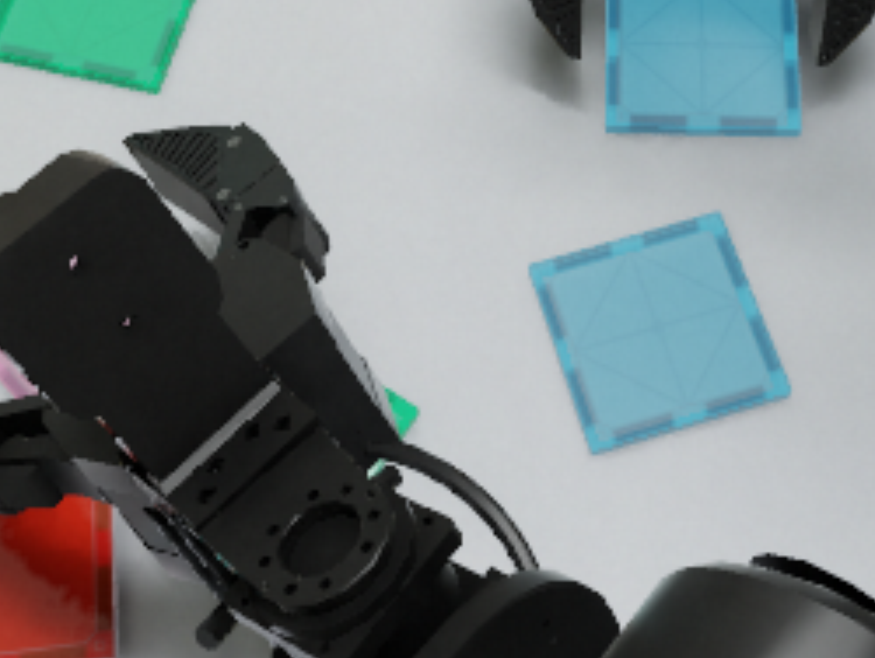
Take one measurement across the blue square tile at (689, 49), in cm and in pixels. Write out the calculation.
Real span ≈ 7.5 cm
Endpoints: (606, 49), (797, 49)
Apparent span = 797 - 606 = 191 px
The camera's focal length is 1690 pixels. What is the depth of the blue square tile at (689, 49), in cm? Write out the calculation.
Distance from the camera = focal length × real span / apparent span = 1690 × 7.5 / 191 = 66.4 cm
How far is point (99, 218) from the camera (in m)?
0.38
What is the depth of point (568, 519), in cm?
58.1
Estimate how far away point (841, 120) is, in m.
0.65
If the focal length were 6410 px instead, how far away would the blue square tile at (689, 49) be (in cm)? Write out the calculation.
Distance from the camera = focal length × real span / apparent span = 6410 × 7.5 / 191 = 251.7 cm
